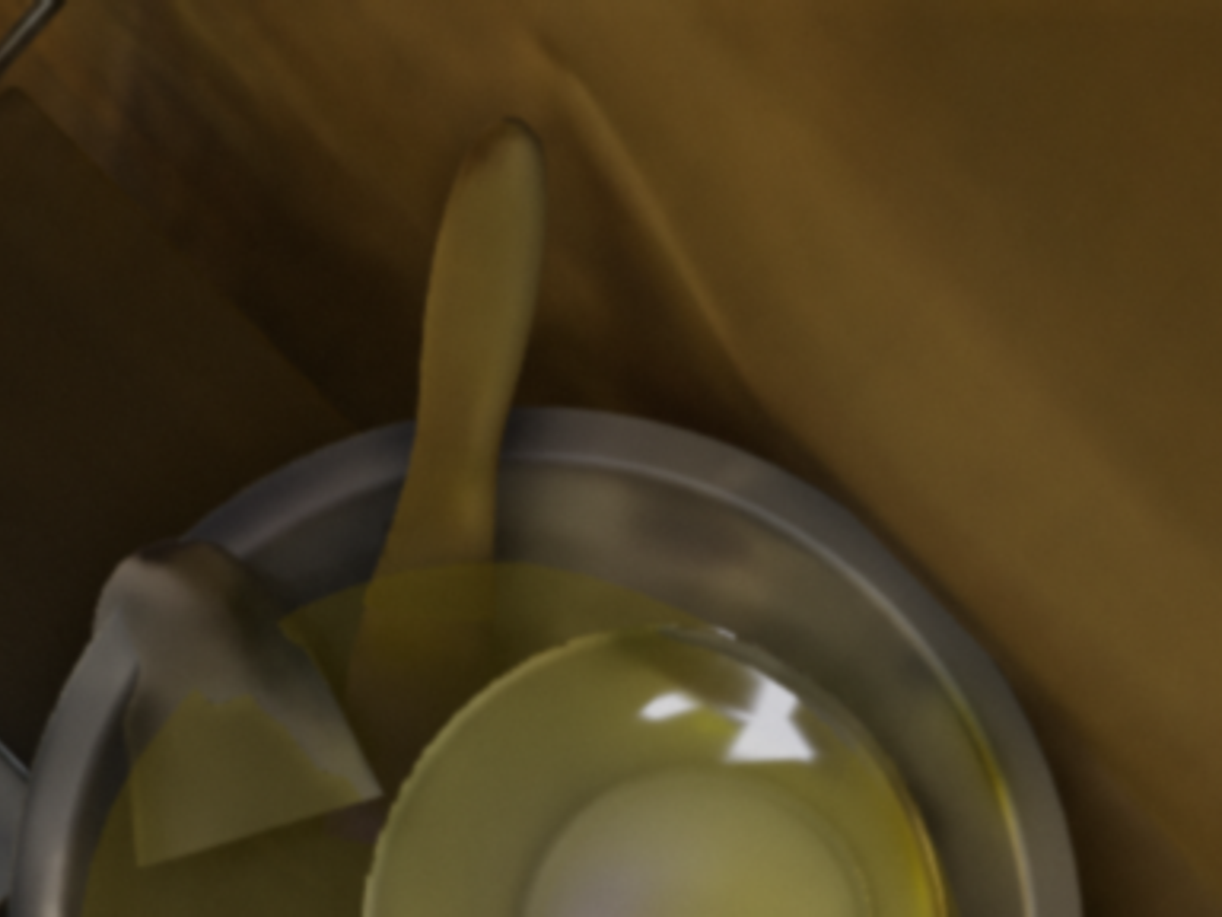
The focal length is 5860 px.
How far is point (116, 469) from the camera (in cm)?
105.1
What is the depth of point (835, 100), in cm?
87.9
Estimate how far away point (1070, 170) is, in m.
0.83
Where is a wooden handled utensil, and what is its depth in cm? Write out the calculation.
Pixel: (469, 425)
Opposite edges: (423, 344), (521, 362)
Apparent size = sqrt((521 - 423)**2 + (362 - 344)**2) = 100 px
Real size ~ 1.7 cm
Distance = focal length * real size / apparent size = 5860 * 1.7 / 100 = 99.6 cm
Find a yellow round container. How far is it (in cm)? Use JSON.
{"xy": [758, 657], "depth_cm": 99.7}
